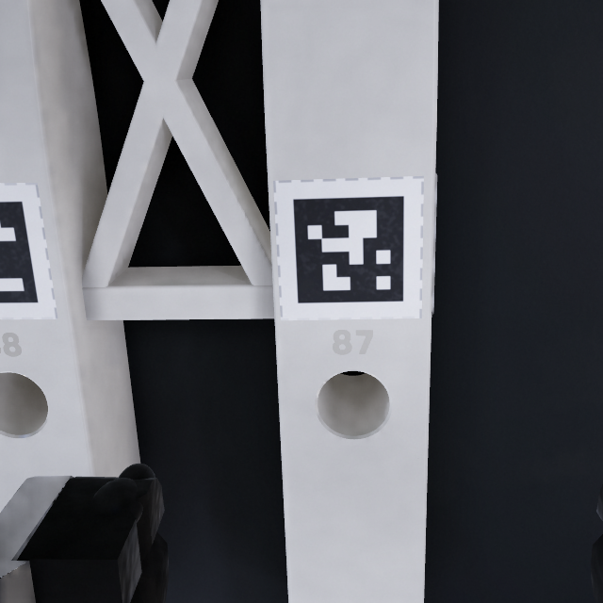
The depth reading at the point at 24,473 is 15.0 centimetres.
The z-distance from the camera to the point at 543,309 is 16.2 centimetres.
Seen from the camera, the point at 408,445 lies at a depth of 14.1 centimetres.
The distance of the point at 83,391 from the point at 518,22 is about 11.7 centimetres.
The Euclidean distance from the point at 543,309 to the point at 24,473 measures 12.1 centimetres.
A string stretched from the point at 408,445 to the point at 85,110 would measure 9.6 centimetres.
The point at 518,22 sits 14.3 centimetres from the camera.
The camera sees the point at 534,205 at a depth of 15.5 centimetres.
